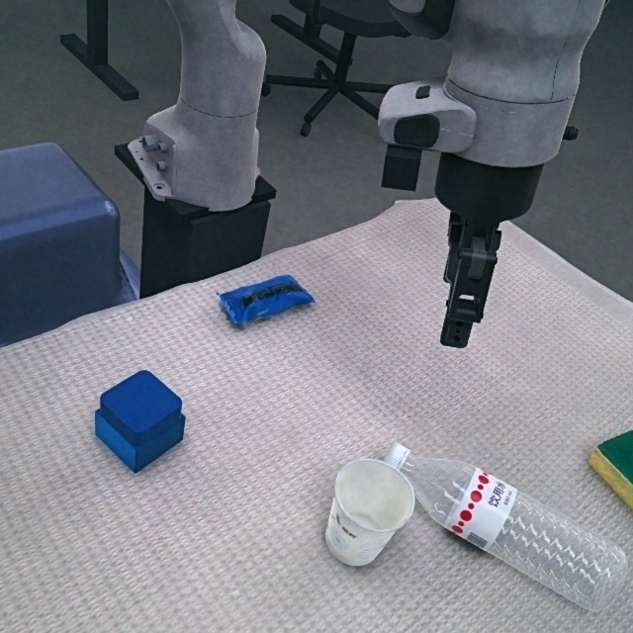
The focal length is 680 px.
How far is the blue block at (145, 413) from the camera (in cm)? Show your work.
Actual size ≈ 8.4 cm
Edges: (109, 449), (170, 389)
Size in the image = √((170 − 109)² + (449 − 389)²) = 86 px
Distance from the camera = focal length × actual size / size in the image = 680 × 8.4 / 86 = 66.4 cm
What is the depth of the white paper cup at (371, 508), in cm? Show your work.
Actual size ≈ 9.6 cm
Edges: (362, 565), (380, 460)
Size in the image = √((380 − 362)² + (565 − 460)²) = 107 px
Distance from the camera = focal length × actual size / size in the image = 680 × 9.6 / 107 = 61.0 cm
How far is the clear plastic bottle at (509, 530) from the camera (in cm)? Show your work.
Actual size ≈ 6.2 cm
Edges: (495, 556), (528, 496)
Size in the image = √((528 − 495)² + (556 − 496)²) = 68 px
Distance from the camera = focal length × actual size / size in the image = 680 × 6.2 / 68 = 62.0 cm
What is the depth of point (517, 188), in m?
0.489
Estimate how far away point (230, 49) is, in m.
0.841
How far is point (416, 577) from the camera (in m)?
0.620
